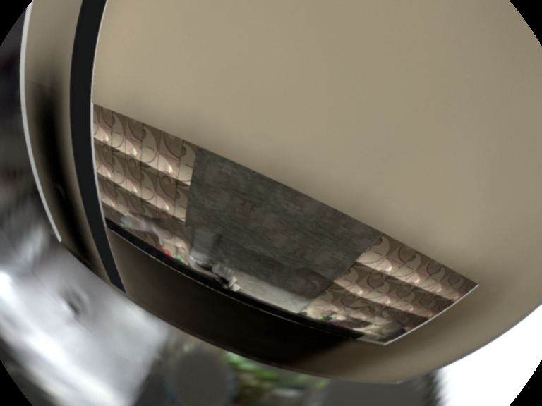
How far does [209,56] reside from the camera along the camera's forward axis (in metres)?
0.450

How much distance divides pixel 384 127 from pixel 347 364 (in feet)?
5.817

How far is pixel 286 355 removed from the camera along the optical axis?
1.402 m

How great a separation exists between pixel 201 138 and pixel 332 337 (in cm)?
123.3

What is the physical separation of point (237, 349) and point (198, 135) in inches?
70.10

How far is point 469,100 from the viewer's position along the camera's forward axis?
1.118ft

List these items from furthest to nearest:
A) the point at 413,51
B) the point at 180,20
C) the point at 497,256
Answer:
the point at 497,256 > the point at 180,20 > the point at 413,51

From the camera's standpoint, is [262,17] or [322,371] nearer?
[262,17]

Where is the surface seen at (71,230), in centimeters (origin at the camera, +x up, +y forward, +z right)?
(-22.8, 125.2, -167.1)

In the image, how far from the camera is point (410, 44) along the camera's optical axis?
32.6 centimetres

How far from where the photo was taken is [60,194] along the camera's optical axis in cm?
101.8

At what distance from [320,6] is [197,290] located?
4.240 feet

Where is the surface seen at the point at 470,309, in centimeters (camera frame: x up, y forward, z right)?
(-59.9, 73.7, 112.5)

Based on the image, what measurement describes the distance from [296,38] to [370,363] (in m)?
2.044

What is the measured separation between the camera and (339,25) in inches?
13.77

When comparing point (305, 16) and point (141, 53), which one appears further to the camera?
point (141, 53)

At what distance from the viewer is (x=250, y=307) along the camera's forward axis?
1.039 m

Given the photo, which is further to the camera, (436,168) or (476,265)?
(476,265)

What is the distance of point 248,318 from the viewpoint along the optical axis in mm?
1125

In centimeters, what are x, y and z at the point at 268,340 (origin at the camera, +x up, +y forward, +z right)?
(-94.5, 127.1, -1.7)

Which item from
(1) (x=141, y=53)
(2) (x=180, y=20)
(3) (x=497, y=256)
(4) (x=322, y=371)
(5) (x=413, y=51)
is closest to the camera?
(5) (x=413, y=51)

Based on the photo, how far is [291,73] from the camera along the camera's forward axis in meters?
0.441

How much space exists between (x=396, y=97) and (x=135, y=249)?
4.355 ft
